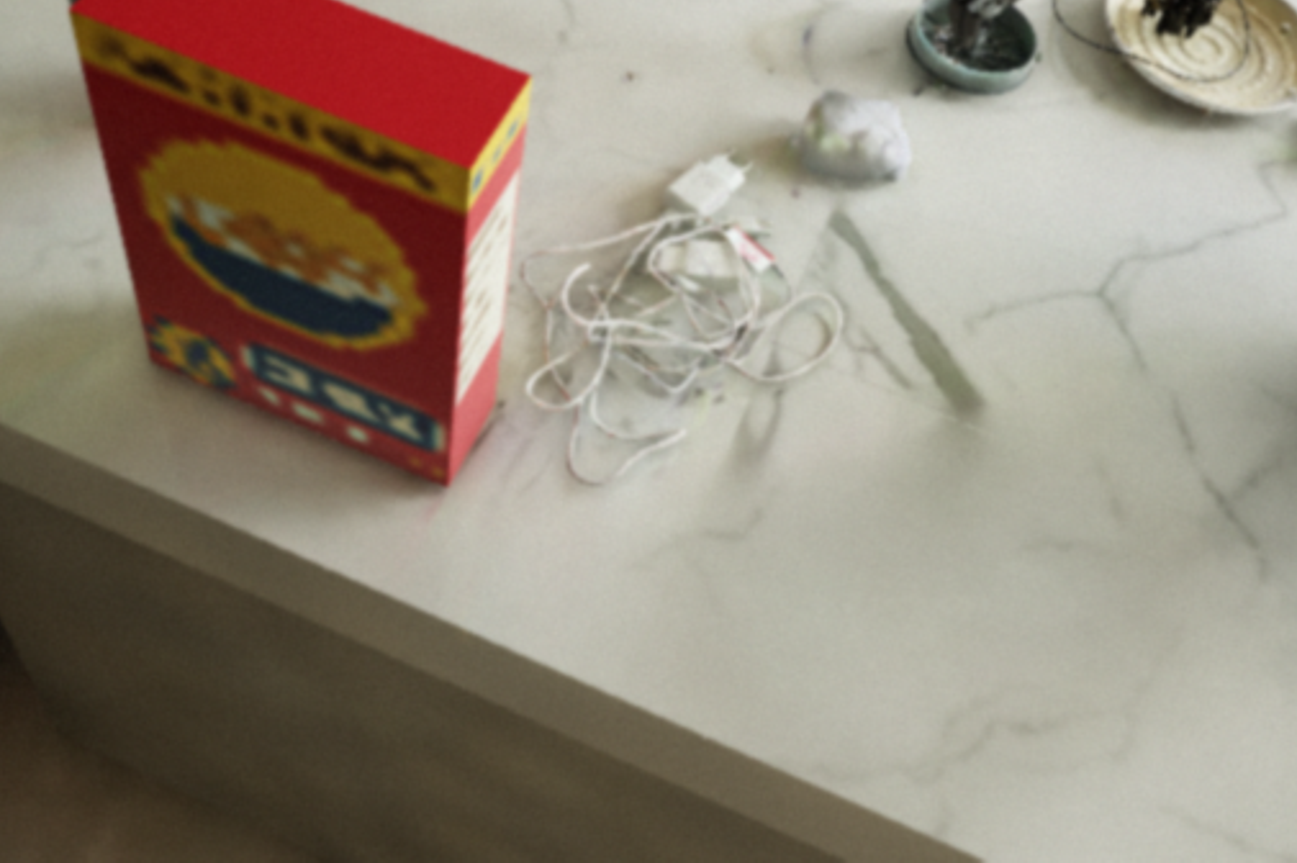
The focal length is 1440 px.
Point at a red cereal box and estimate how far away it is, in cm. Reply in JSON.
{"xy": [324, 127], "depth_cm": 69.3}
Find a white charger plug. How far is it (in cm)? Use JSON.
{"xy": [697, 183], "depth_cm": 108.1}
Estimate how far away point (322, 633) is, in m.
1.132
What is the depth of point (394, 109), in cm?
69.2
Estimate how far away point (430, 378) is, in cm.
83.0
